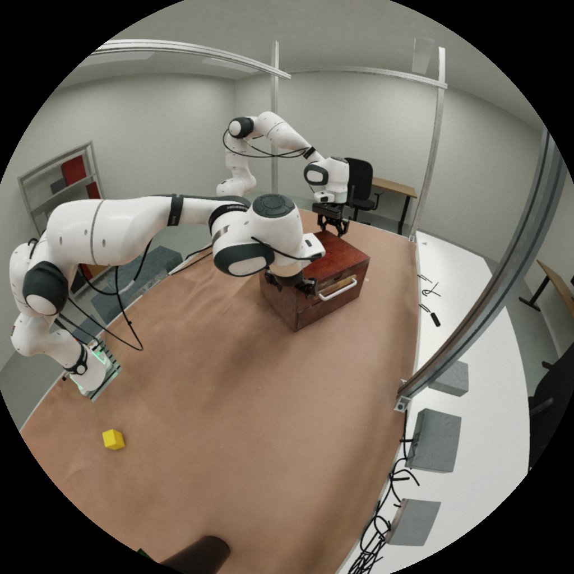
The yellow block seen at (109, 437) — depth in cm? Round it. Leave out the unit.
34
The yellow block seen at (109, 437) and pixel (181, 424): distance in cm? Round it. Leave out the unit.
26
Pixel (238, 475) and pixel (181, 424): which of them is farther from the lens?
pixel (181, 424)
